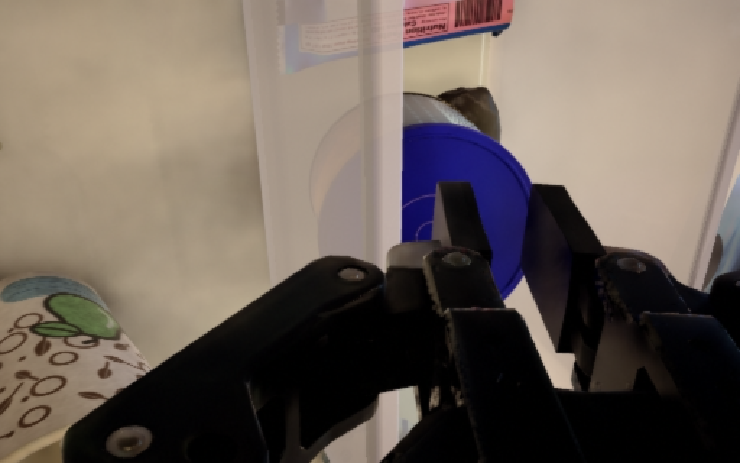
Quick check: fingertips to the point at (x=257, y=251), along the approach axis, how far? -> 15.7 cm.
Quick check: fingertips to the point at (x=42, y=411), along the approach axis, how far? -> 1.7 cm.
Quick check: fingertips to the point at (x=525, y=187), along the approach axis, how far? -> 10.7 cm.
how far left or right do the fingers have to go to be in line with the point at (x=257, y=251) -> 8.1 cm left.
